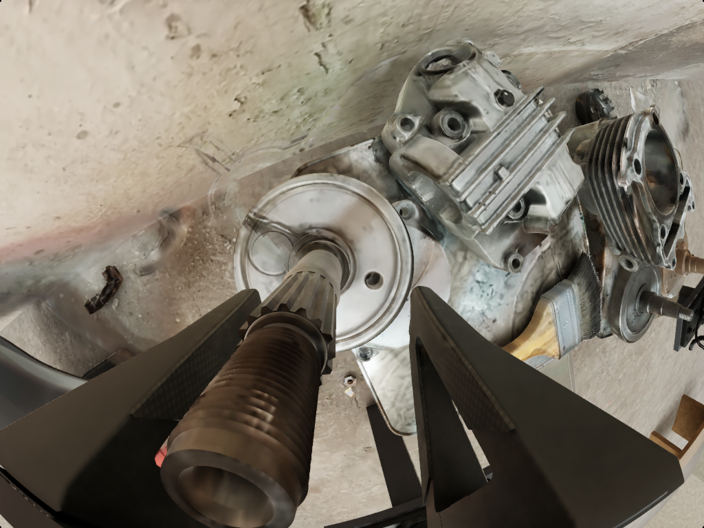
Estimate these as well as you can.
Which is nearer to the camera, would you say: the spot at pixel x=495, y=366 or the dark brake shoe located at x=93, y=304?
the spot at pixel x=495, y=366
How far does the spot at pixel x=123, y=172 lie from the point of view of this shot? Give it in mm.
~204 millimeters
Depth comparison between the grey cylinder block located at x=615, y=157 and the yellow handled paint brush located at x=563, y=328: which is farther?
the yellow handled paint brush
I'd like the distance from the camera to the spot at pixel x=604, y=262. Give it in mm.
~234 millimeters
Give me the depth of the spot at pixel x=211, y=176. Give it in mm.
~352 millimeters
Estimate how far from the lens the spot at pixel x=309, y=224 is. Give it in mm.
~156 millimeters
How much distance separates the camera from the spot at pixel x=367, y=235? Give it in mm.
~158 millimeters
